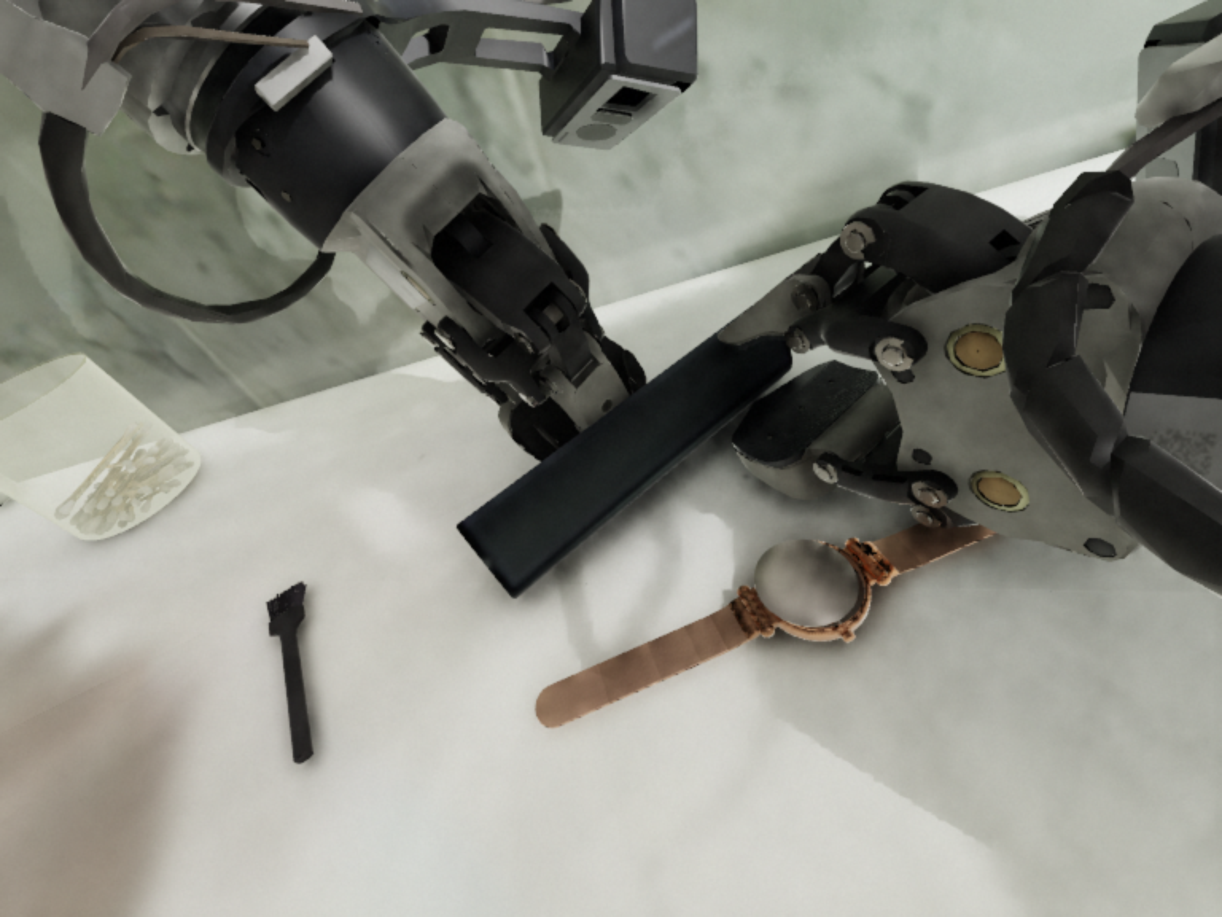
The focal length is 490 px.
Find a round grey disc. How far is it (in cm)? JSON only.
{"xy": [825, 578], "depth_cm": 14.9}
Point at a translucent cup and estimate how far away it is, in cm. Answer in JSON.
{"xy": [131, 457], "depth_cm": 27.3}
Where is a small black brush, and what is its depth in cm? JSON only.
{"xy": [282, 620], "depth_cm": 19.8}
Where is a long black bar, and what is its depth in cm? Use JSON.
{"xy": [691, 394], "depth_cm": 18.7}
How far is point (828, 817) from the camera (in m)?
0.118
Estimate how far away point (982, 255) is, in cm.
10.3
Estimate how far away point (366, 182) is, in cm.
12.9
